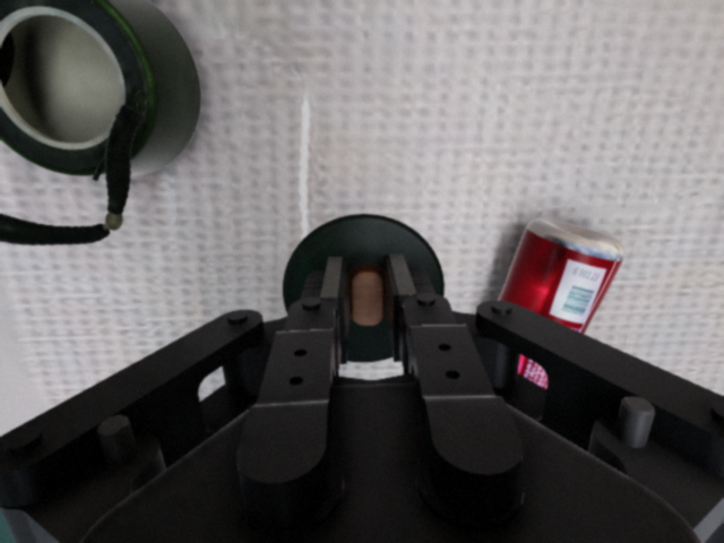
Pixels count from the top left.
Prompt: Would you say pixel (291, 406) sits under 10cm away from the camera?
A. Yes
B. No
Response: A

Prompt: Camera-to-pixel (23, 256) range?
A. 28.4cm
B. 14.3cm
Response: A

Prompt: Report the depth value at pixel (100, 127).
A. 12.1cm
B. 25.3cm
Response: B

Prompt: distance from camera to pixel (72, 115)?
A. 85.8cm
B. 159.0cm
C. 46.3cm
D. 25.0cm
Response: D

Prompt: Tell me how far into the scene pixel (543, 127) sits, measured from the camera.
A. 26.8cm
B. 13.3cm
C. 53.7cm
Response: A

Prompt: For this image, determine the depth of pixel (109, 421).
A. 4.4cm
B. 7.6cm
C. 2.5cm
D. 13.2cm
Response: B

